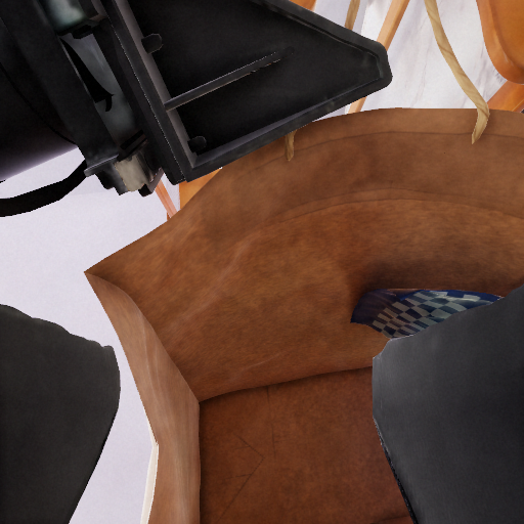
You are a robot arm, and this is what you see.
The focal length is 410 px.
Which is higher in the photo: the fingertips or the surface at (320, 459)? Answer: The fingertips are higher in the photo.
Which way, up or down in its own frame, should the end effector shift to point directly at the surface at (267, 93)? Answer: In the gripper's frame, pointing straight at the surface at (267, 93) requires the gripper to move up.
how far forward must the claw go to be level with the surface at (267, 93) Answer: 9.2 cm.
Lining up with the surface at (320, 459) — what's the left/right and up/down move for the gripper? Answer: Just 5.5 cm to the right and 26.8 cm down.
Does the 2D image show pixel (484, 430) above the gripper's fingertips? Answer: No.
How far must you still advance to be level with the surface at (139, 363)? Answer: Still 4.7 cm.
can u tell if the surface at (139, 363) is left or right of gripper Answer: Looks like left.
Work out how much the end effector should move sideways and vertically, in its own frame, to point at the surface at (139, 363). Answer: To line the gripper up with the surface at (139, 363) in its own frame, it should move 3.8 cm to the left and 4.1 cm down.
